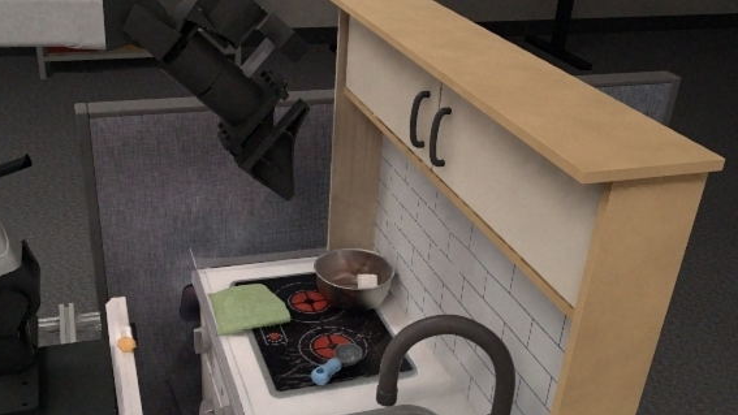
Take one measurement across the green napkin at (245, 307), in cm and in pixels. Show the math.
Physical span ≈ 9.6 cm
Endpoints: (214, 314), (280, 300)
Span in pixels = √((280 − 214)² + (314 − 300)²) = 67 px
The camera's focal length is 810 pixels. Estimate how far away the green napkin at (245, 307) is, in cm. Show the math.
Depth = focal length × physical span / span in pixels = 810 × 9.6 / 67 = 116.1 cm
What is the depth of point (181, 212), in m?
1.29
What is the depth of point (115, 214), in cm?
125.8
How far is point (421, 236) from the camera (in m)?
1.09
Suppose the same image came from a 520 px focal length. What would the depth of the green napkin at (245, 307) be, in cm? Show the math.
Depth = focal length × physical span / span in pixels = 520 × 9.6 / 67 = 74.5 cm
